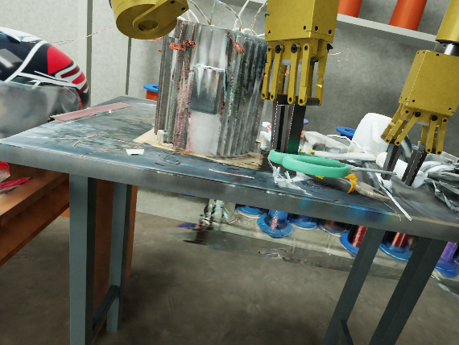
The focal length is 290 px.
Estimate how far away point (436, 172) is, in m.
0.627
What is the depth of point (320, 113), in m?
2.459
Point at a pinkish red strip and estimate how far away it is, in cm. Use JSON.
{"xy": [72, 117], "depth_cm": 59.6}
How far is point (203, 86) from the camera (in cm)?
48.4
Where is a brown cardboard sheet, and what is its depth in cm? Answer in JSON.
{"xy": [246, 158], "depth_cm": 58.7}
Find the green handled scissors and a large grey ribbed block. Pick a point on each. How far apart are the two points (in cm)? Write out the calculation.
Green handled scissors: at (296, 164), depth ≈ 31.6 cm
Large grey ribbed block: at (201, 118), depth ≈ 53.3 cm
Offset in the image plane ≈ 16.2 cm
Depth offset = 53.3 − 31.6 = 21.7 cm
Straight-line distance = √(offset in the image plane² + depth offset²) = √(16.2² + 21.7²) = 27.1 cm
